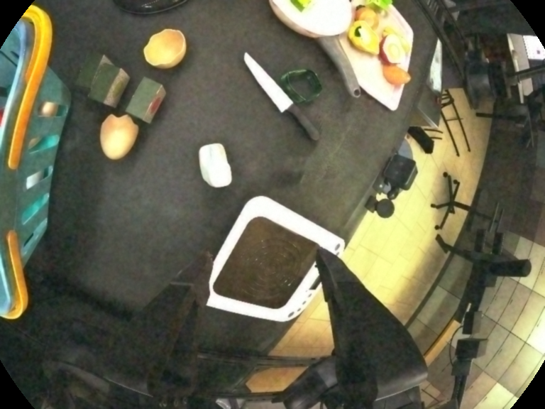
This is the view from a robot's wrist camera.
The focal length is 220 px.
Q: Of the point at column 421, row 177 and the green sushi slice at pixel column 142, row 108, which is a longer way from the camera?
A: Probably the point at column 421, row 177.
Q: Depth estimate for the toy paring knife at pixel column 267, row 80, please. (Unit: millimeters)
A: The toy paring knife at pixel column 267, row 80 sits about 218 millimeters away.
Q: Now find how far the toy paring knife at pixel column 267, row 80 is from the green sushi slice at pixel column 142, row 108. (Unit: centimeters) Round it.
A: ~14 centimeters
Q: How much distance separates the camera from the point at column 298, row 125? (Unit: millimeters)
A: I'd estimate 249 millimeters.
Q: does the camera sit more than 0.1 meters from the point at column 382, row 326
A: No.
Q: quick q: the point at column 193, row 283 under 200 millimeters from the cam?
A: Yes.
